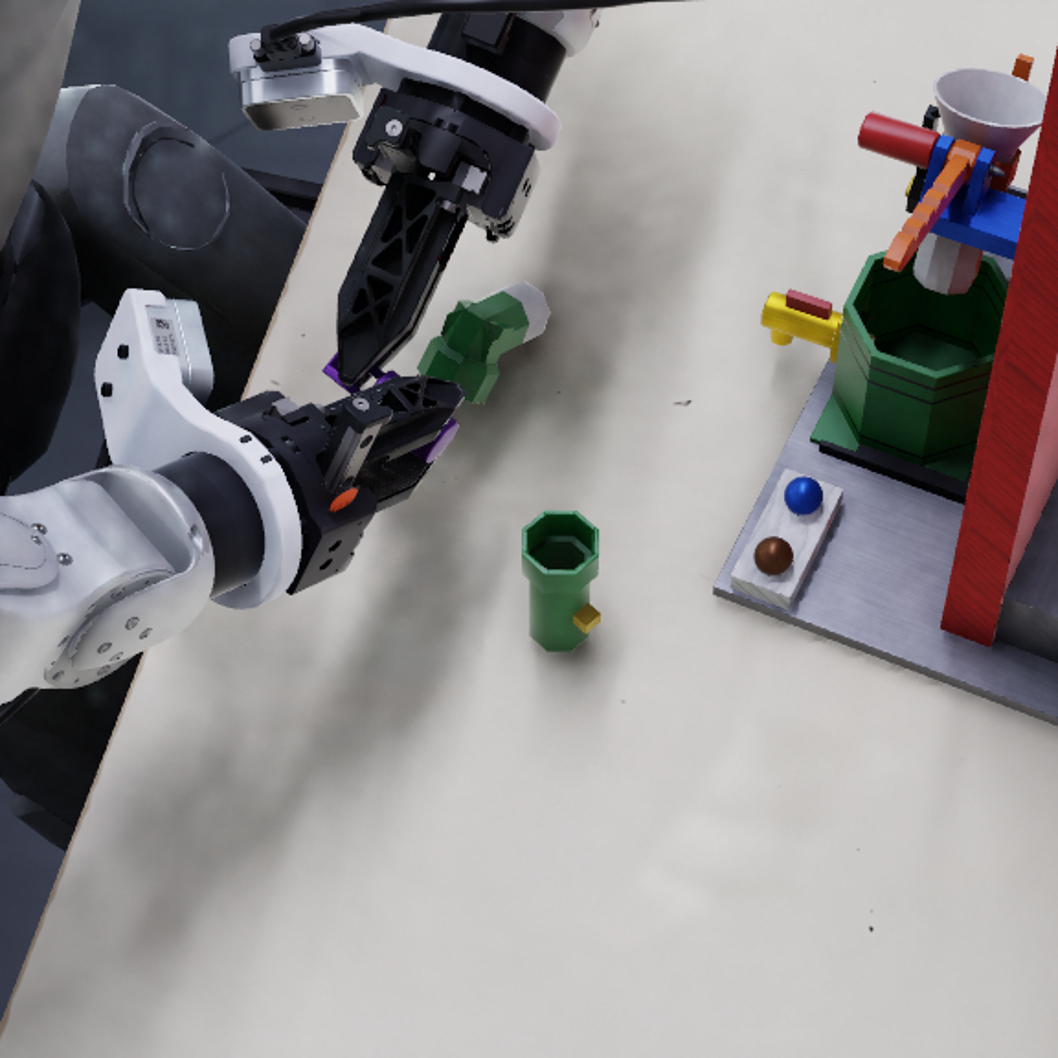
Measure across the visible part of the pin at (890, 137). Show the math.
Physical span ≈ 2.8 cm
Edge pixels: (859, 127), (932, 151)
Span in pixels = √((932 - 859)² + (151 - 127)²) = 77 px
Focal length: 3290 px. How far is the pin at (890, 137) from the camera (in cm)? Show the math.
Distance = focal length · physical span / span in pixels = 3290 · 2.8 / 77 = 119.6 cm
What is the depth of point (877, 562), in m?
1.249
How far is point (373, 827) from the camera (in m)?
1.204
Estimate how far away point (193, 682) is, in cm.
124.1
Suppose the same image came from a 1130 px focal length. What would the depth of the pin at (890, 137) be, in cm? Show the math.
Distance = focal length · physical span / span in pixels = 1130 · 2.8 / 77 = 41.1 cm
